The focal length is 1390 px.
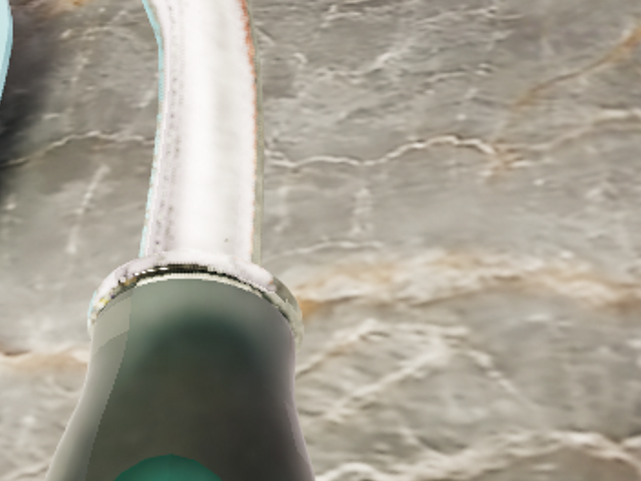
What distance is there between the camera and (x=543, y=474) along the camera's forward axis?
8.24 inches

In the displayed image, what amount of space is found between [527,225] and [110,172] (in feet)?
0.28

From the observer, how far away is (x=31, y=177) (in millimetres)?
282

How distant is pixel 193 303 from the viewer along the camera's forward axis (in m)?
0.09

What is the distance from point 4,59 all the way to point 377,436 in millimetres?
115

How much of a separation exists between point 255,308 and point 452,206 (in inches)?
6.12

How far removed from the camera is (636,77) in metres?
0.25

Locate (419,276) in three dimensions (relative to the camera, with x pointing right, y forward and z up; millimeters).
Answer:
(17, 239, -6)

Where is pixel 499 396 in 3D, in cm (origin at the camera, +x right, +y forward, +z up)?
(2.8, 22.0, -2.4)

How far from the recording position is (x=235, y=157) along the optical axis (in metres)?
0.11

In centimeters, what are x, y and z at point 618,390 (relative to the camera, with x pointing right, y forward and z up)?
(4.5, 21.5, -2.3)

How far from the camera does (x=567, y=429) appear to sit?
0.21 m

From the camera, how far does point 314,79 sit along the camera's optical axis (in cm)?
27.7

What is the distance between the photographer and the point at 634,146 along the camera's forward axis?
0.24m

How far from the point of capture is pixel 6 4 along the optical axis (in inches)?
11.20
